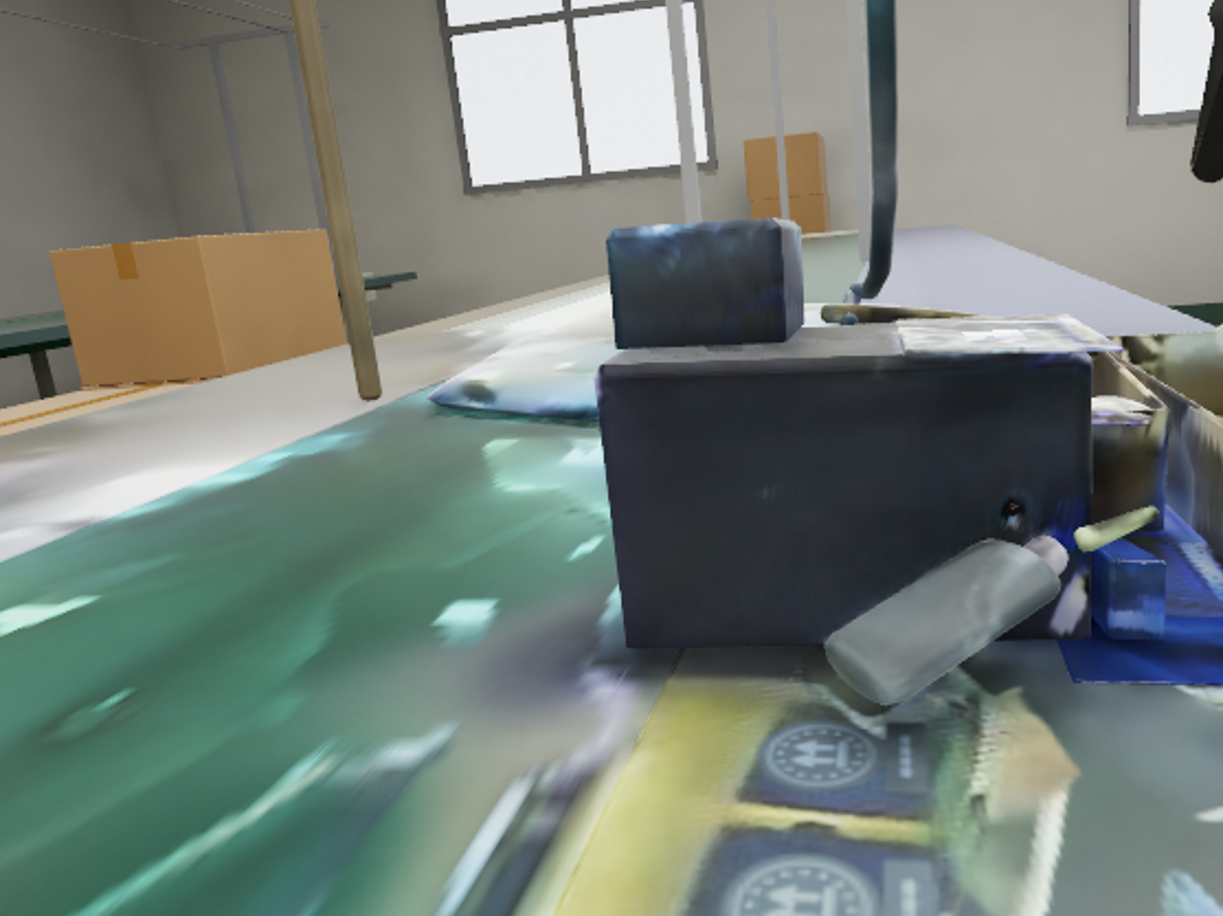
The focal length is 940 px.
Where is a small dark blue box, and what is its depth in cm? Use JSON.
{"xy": [716, 275], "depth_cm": 33.8}
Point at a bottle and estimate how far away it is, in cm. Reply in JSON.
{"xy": [923, 633], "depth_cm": 25.5}
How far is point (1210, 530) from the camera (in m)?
0.375
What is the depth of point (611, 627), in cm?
36.2
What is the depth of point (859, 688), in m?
0.260
